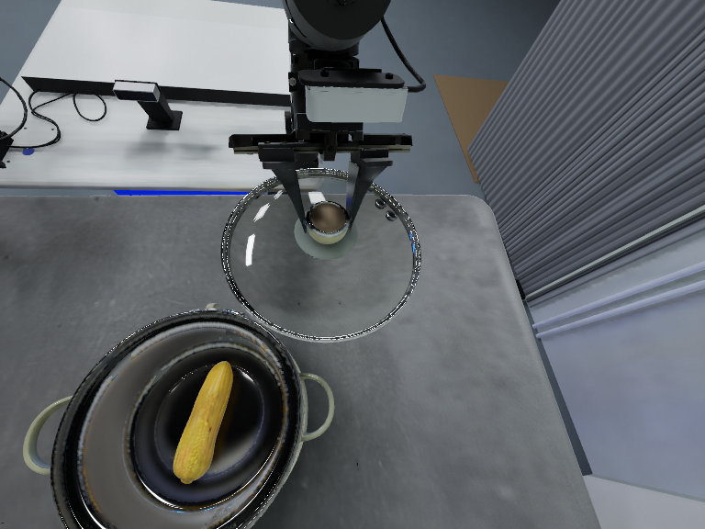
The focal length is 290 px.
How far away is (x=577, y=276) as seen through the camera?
46.43 inches

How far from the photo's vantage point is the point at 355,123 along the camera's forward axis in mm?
243

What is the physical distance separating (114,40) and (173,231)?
55.3 centimetres

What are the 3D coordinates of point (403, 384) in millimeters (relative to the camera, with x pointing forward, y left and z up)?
(480, -85, -199)

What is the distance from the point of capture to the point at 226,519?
0.915ft

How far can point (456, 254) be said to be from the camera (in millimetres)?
614

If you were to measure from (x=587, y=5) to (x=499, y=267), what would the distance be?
126.5 cm

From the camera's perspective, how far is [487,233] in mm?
653

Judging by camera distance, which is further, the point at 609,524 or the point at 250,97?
the point at 609,524

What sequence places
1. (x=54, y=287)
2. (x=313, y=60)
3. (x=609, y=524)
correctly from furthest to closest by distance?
(x=609, y=524), (x=54, y=287), (x=313, y=60)

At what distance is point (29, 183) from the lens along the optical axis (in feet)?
1.790

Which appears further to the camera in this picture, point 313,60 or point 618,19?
point 618,19

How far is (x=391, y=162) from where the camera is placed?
268 millimetres

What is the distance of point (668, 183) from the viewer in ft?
2.895

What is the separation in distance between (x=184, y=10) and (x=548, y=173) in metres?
1.483

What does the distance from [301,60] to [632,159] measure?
126.2 centimetres

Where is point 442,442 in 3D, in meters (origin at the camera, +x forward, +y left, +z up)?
(0.450, -0.140, -0.277)
